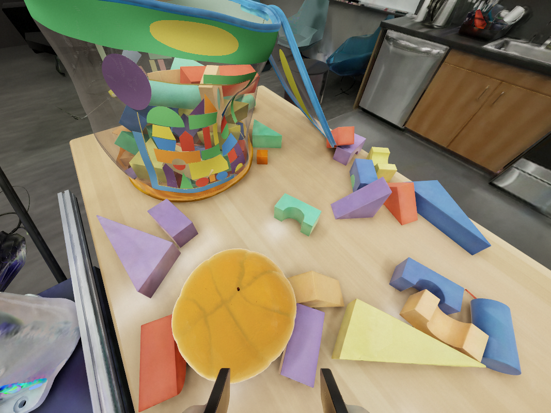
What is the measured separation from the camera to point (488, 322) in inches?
10.39

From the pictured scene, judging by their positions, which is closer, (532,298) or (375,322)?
(375,322)

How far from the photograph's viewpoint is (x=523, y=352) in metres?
0.273

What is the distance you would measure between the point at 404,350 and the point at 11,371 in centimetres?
49.1

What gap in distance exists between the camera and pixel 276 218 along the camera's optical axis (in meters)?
0.380

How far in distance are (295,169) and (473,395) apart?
42.7 centimetres

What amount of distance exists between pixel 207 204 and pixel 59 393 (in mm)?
363

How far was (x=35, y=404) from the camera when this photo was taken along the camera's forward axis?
279 millimetres

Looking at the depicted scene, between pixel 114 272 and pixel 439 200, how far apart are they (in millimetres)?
569

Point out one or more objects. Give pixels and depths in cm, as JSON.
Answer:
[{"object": "blue wedge block", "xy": [437, 215], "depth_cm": 37.6}, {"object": "yellow building block", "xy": [402, 344], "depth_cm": 24.1}, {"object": "green arch block", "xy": [305, 216], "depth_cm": 34.6}, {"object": "round orange disc", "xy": [245, 310], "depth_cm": 19.2}]

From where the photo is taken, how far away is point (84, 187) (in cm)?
41.0

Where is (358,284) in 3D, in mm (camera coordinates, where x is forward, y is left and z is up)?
(317, -128, -121)

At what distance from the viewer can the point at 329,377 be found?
0.421 feet

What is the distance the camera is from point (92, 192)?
402mm

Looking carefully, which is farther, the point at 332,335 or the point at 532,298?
the point at 532,298

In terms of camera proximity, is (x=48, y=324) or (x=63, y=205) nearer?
(x=48, y=324)

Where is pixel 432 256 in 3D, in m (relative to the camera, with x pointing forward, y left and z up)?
(0.351, -0.267, -0.086)

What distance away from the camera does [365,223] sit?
1.268 feet
